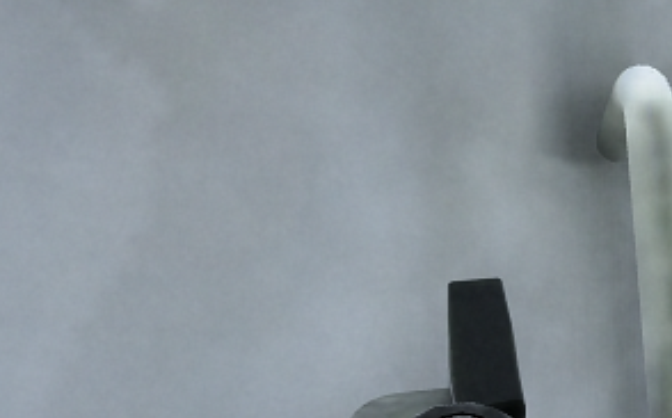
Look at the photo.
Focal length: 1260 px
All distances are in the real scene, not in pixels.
Prompt: How much distance lies between pixel (293, 314) and pixel (376, 224), point to point? Round it.
Response: roughly 2 cm

Prompt: how far between pixel (14, 179) and pixel (264, 58)
Round it.
Response: roughly 5 cm

Prompt: What depth would a depth sensor at the camera report for pixel (264, 58)? Round it.
Response: roughly 22 cm

Prompt: Quick one: depth of pixel (339, 373)? Round it.
Response: roughly 19 cm

Prompt: whether pixel (14, 179) is farther from the viewer than pixel (641, 161)
Return a boolean.
Response: true

